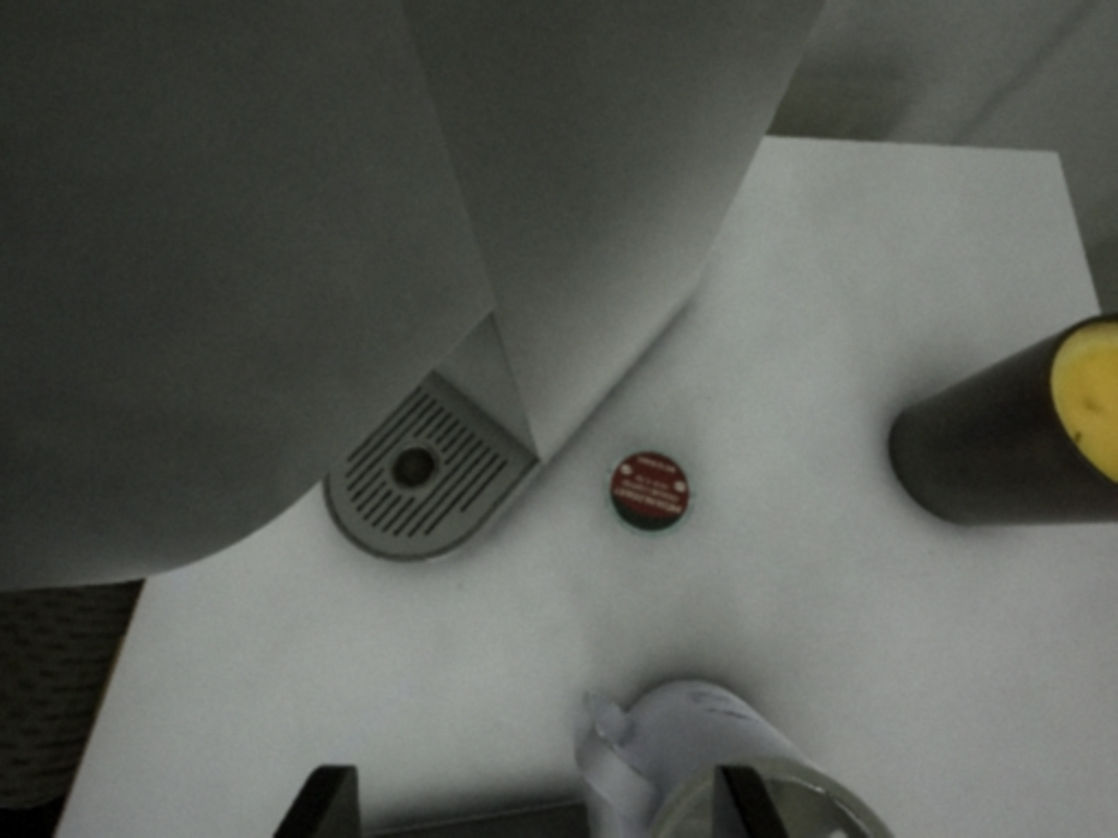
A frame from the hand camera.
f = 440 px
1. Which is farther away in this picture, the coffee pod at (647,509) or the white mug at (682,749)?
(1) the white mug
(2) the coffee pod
(2)
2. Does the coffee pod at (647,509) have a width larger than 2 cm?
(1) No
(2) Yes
(2)
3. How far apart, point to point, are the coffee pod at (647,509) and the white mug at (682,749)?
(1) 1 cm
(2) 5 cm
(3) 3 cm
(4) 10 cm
(4)
